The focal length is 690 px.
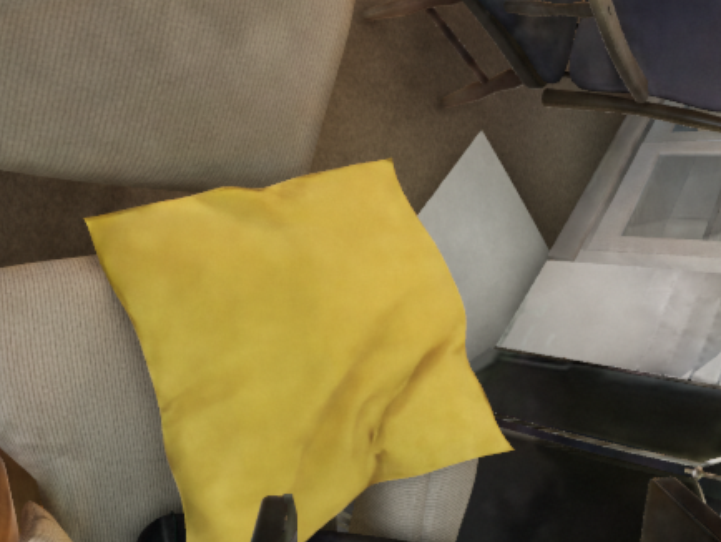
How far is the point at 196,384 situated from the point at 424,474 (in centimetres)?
30.1

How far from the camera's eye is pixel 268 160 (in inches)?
34.84

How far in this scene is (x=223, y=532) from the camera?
675 millimetres

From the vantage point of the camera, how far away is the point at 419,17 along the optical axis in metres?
1.593

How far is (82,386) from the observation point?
66.3 centimetres

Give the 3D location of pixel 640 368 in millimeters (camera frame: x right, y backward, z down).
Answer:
(649, -1499, 216)

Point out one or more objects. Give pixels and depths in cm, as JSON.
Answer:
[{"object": "yellow pillow", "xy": [256, 321], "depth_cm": 68.3}]

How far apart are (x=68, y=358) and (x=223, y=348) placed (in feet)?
0.525

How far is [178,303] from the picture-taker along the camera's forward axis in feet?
2.180

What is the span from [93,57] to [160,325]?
32.4cm

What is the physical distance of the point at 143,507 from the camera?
28.81 inches

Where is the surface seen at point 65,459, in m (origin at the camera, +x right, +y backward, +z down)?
(-0.310, -0.661, 0.195)

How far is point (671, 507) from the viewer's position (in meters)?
0.138

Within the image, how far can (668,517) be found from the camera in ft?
0.458
